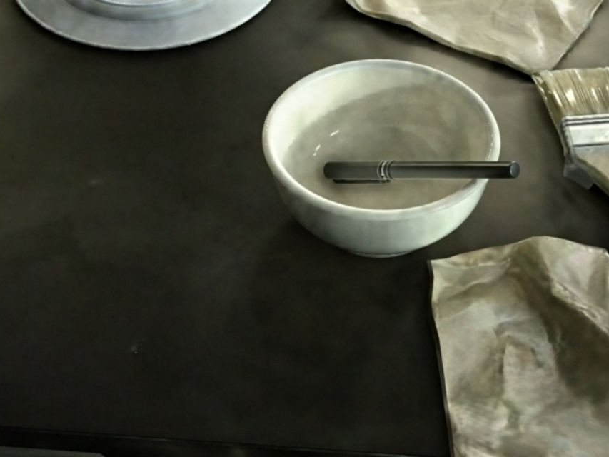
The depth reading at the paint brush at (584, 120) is 105 cm.
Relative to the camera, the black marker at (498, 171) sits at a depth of 92 cm.
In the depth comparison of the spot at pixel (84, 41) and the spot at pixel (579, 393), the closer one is the spot at pixel (579, 393).
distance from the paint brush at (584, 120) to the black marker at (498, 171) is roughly 15 cm
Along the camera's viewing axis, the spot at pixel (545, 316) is 93 cm out.
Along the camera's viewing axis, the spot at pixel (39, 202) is 102 cm out.
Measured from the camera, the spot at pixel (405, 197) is 101 cm away.
